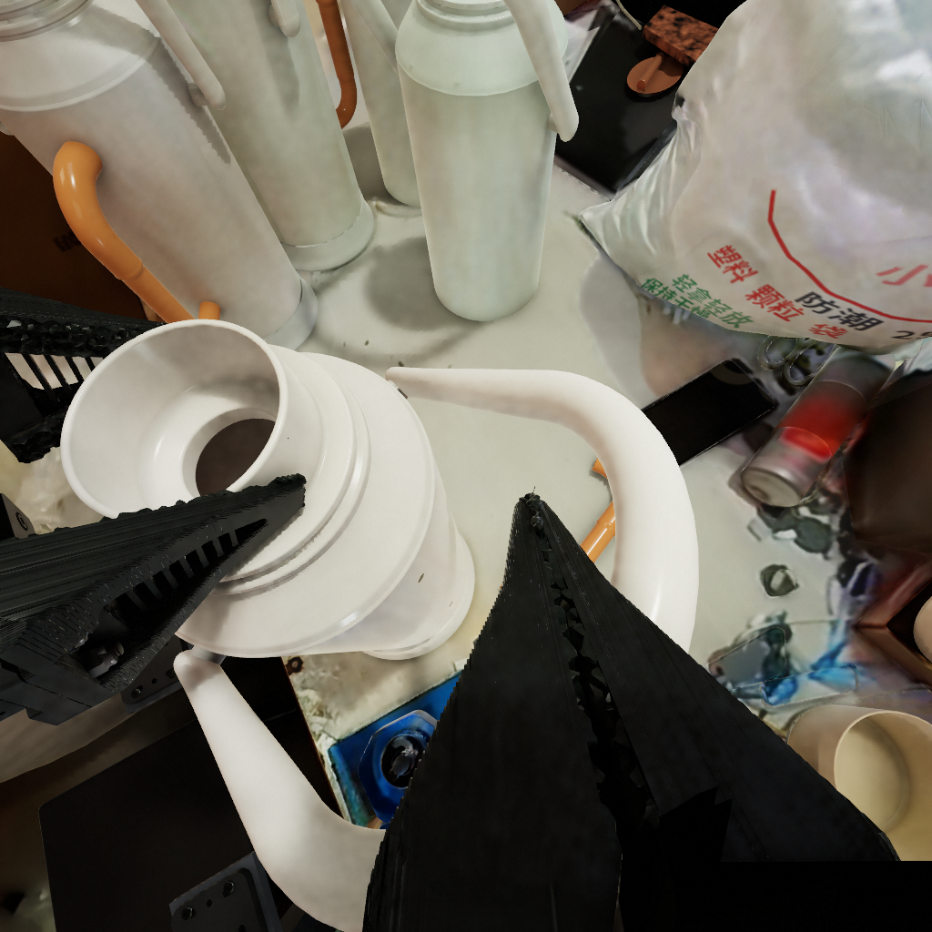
Estimate the physical length of the spray can from the picture.
0.20 m.

